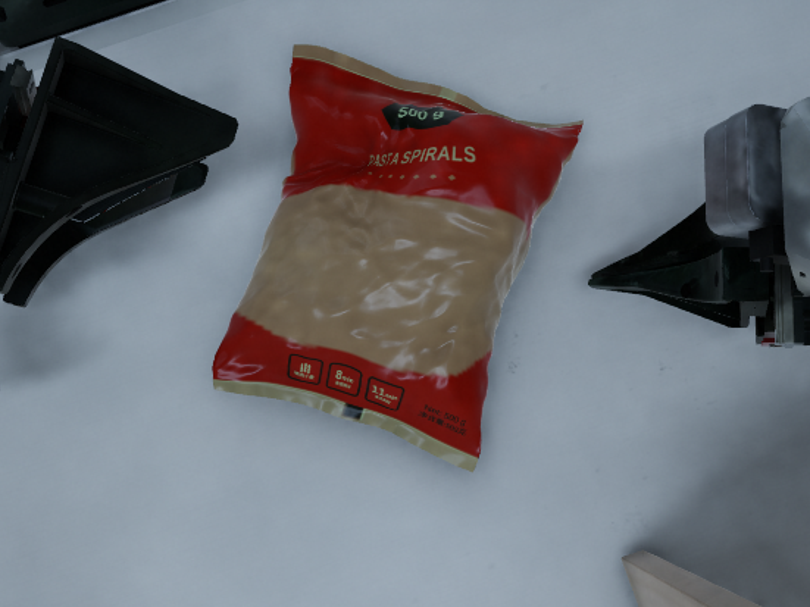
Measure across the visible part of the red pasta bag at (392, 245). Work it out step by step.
Actual size ≈ 20.2 cm
Edges: (344, 418), (438, 85)
Size in pixels = √((438 - 344)² + (418 - 85)²) = 346 px
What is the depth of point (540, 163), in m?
0.439
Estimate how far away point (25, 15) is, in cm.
50.4
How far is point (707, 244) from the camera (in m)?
0.358
